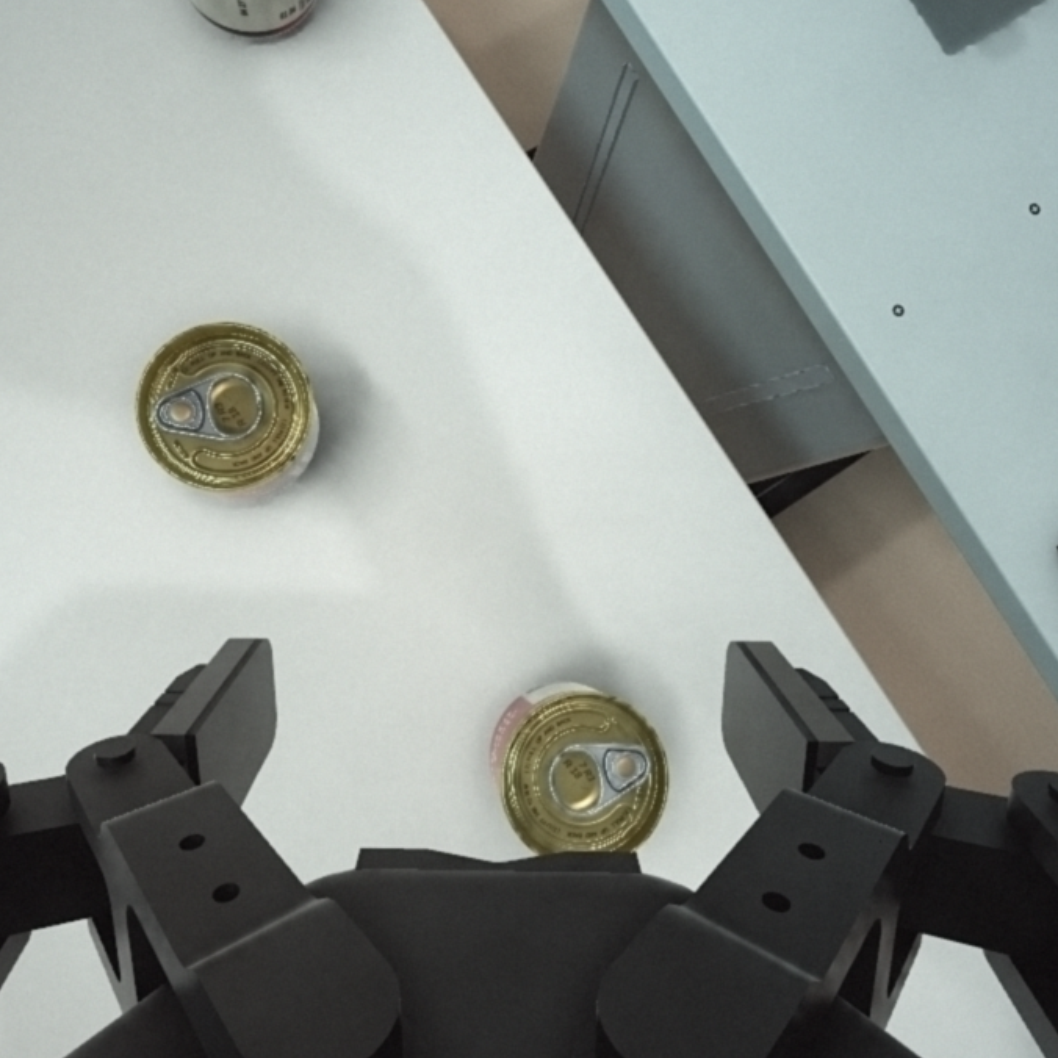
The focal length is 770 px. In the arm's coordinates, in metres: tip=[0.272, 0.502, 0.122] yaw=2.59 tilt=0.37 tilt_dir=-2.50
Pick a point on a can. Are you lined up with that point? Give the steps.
Can: pixel (244, 385)
Going straight down, the gripper lands at: (447, 632)
Offset right in the image ≈ -0.067 m
Offset up in the image ≈ 0.078 m
Image right, in the arm's axes = (cos(yaw), sin(yaw)) = (cos(2.59), sin(2.59)) = (-0.852, 0.524)
Image up, in the arm's axes = (-sin(yaw), cos(yaw)) = (-0.524, -0.852)
Move = offset right * image right + offset up * image up = -0.067 * (-0.852, 0.524) + 0.078 * (-0.524, -0.852) = (0.016, -0.102) m
New position = tip + move = (0.272, 0.502) + (0.016, -0.102) = (0.288, 0.400) m
Length of the move = sqrt(0.016^2 + (-0.102)^2) = 0.103 m
Lined up (within 0.02 m)? 0.103 >= 0.02, so no
